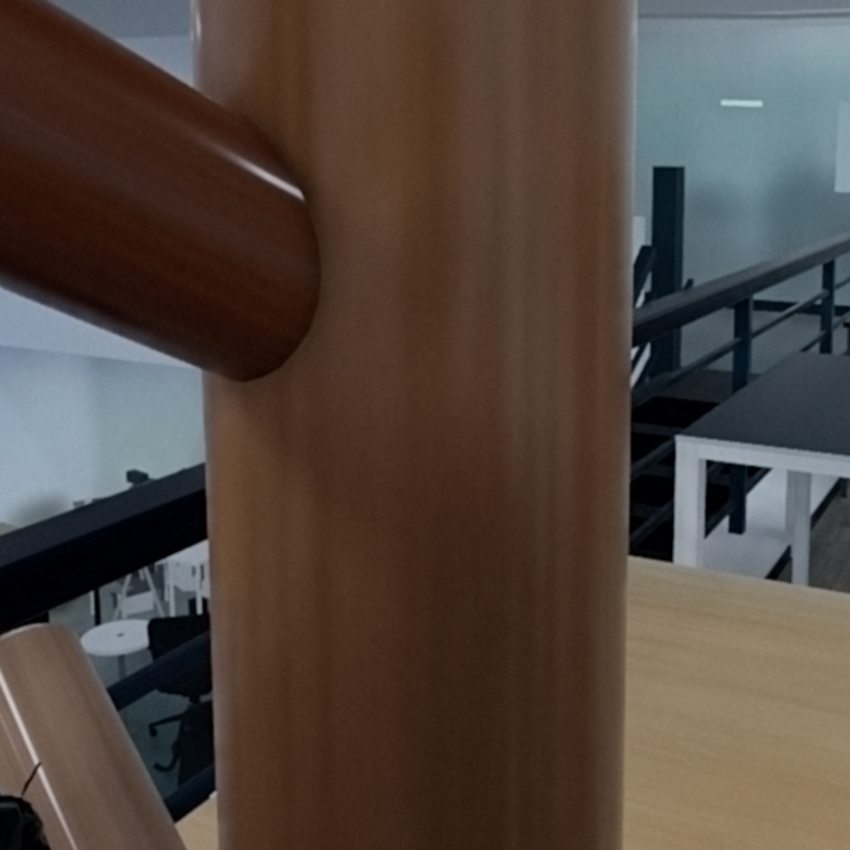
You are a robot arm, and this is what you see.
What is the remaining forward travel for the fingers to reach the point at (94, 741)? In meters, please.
The point at (94, 741): 0.045m.
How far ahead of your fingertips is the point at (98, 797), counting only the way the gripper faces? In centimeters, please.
3.8cm.
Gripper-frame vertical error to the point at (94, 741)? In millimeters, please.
Shift 25mm down.
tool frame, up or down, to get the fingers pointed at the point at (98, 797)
You'd move down.
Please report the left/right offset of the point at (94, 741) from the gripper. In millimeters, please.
55mm left, more or less.
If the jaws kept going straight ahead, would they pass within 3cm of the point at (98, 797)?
No
